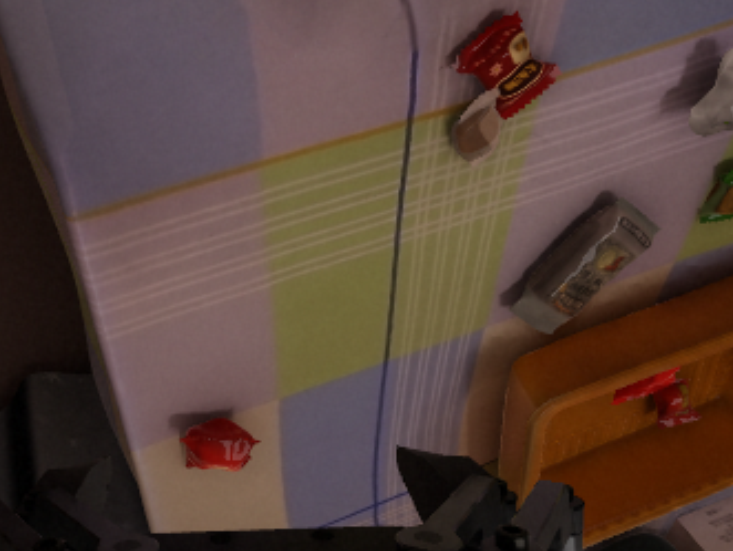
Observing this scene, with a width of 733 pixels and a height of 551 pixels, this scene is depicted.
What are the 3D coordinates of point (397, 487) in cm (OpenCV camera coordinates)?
(1.9, 16.5, 53.6)

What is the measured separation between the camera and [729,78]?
0.39 m

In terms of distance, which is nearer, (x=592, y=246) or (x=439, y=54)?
(x=439, y=54)

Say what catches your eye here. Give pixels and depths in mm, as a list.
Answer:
- grey snack packet [581, 262]: 423 mm
- green wrapped candy [729, 195]: 459 mm

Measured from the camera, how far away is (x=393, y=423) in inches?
18.87

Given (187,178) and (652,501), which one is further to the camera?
(652,501)

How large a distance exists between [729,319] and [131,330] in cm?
38.6

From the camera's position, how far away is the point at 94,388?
1.19 m

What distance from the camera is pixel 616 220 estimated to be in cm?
41.8

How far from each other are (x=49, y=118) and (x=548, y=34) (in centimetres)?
22.2

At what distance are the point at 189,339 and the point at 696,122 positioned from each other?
27.7cm

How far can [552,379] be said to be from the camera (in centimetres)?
46.6

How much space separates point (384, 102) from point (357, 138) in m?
0.02

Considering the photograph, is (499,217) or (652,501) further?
(652,501)

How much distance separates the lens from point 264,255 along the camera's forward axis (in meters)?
0.33

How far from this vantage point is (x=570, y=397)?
43.1 centimetres

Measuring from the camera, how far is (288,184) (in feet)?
1.03

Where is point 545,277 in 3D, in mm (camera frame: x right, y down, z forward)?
(98, 2, 429)
